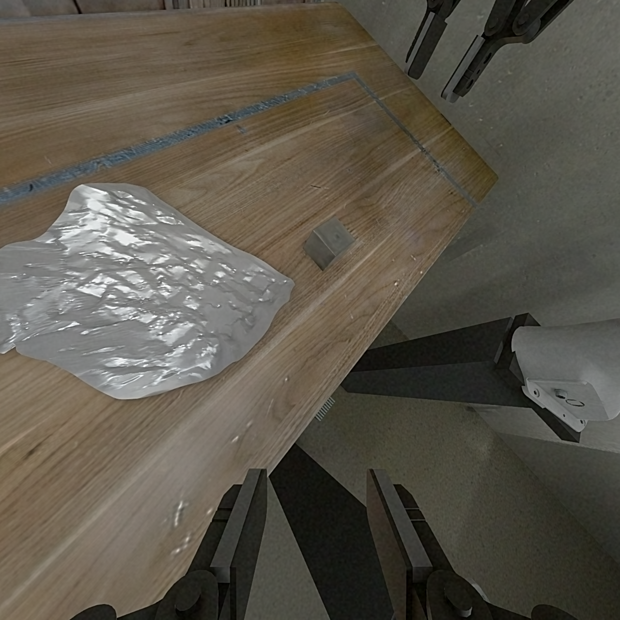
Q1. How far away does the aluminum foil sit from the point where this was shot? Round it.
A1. Estimated at 0.30 meters.

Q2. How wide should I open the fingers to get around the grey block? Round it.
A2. Around 0.07 meters, I'd say.

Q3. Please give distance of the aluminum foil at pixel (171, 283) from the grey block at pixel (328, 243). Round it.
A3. Close to 0.22 meters.

